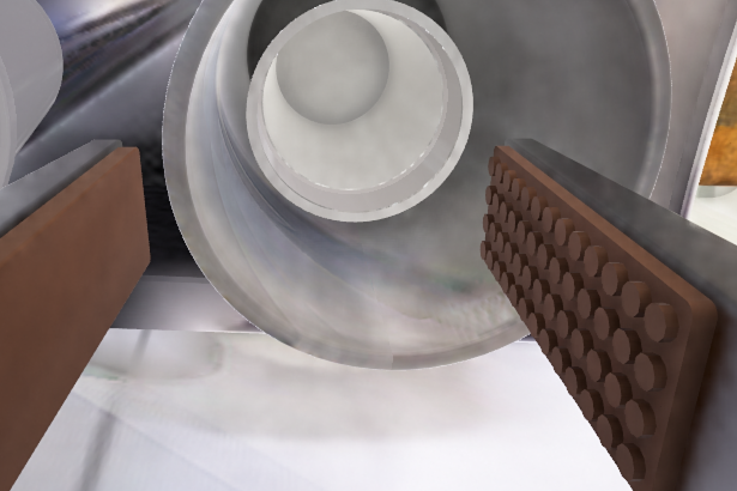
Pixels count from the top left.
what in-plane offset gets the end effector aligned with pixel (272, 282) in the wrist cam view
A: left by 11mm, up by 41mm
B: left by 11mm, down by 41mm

B

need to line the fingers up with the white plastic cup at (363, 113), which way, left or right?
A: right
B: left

A

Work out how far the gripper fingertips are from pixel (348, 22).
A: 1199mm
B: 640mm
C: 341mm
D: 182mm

D

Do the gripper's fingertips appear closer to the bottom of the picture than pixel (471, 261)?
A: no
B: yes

A

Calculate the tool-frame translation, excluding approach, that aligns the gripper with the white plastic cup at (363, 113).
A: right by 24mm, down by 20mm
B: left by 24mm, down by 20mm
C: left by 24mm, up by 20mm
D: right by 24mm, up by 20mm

A

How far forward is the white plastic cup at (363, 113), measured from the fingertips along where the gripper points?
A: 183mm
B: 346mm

A

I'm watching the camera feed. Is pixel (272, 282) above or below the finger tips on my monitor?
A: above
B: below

B

